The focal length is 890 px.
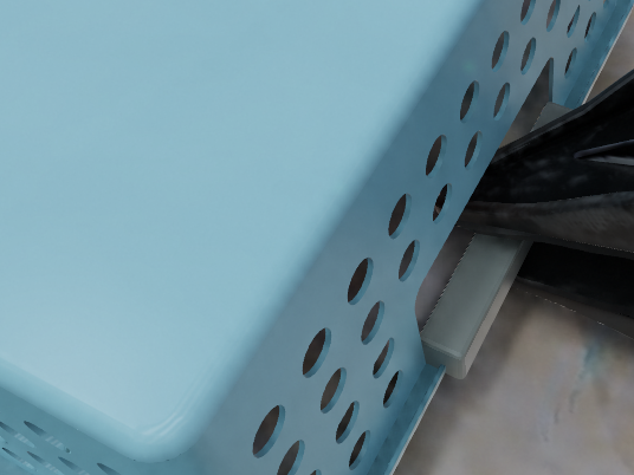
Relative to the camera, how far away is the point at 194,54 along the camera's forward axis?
0.518 feet

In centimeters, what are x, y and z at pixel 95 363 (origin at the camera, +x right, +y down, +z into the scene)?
(-3.0, 1.7, 12.9)

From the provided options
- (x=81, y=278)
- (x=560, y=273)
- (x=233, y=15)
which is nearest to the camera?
(x=81, y=278)

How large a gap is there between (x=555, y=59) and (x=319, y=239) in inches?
4.40

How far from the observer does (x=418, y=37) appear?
153 mm

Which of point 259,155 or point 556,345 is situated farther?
point 556,345

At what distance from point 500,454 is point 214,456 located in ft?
0.345

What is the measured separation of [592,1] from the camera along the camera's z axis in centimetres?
23.3

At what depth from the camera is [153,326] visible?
13.1 cm

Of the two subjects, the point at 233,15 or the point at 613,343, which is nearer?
the point at 233,15

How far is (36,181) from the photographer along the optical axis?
148 mm

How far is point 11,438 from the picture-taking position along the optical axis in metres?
0.179

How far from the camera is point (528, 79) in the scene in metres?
0.204

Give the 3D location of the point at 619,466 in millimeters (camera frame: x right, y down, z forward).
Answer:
(72, 55, 211)

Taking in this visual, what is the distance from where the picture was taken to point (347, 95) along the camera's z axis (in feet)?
0.487

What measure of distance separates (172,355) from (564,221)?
93mm

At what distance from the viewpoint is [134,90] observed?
0.510 feet

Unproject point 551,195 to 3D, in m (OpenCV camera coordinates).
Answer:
(0.053, -0.009, 0.199)

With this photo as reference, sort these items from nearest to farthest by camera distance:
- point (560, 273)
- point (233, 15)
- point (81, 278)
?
point (81, 278), point (233, 15), point (560, 273)

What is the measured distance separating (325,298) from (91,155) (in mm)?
45

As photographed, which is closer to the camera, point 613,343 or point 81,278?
point 81,278

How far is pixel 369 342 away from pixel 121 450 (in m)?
0.059
